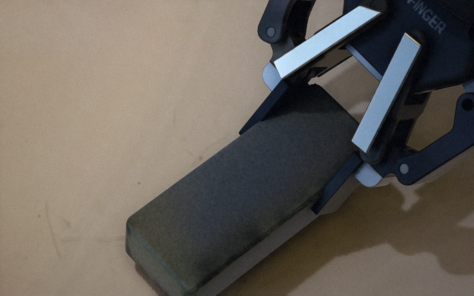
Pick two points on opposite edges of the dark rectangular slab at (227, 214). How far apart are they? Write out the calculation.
Actual span ≈ 13.0 cm
Edges: (146, 275), (356, 120)
Span in the image = sqrt((356 - 146)^2 + (275 - 120)^2) = 261 px
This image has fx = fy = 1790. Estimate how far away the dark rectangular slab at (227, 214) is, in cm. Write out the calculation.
Depth = focal length * actual span / span in the image = 1790 * 13.0 / 261 = 89.2 cm
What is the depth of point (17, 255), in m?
0.88
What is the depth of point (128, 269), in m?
0.89
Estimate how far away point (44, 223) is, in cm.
89.3
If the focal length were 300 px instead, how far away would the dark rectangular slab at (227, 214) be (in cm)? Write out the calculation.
Depth = focal length * actual span / span in the image = 300 * 13.0 / 261 = 14.9 cm
